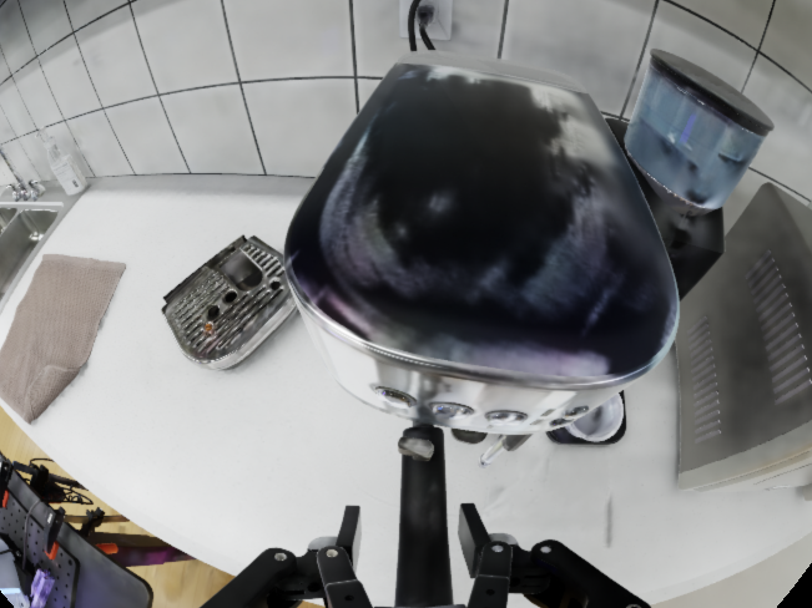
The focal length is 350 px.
fingertip-to-spot at (639, 527) distance:
34.8 cm
the drip tray grid from fingertips, gripper axes:
23.4 cm to the left; 11.4 cm up; 25.5 cm forward
sideways offset of the spot at (302, 522) from fingertips:
10.5 cm to the left
side offset from the jaws to the drip tray at (245, 351):
18.7 cm to the left
in-plane offset from the gripper's centerline to the spot at (707, 259):
26.8 cm to the right; 14.3 cm up
gripper advance to level with the drip tray at (245, 351):
23.3 cm
fingers to the spot at (302, 522) forward along the approach axis:
16.0 cm
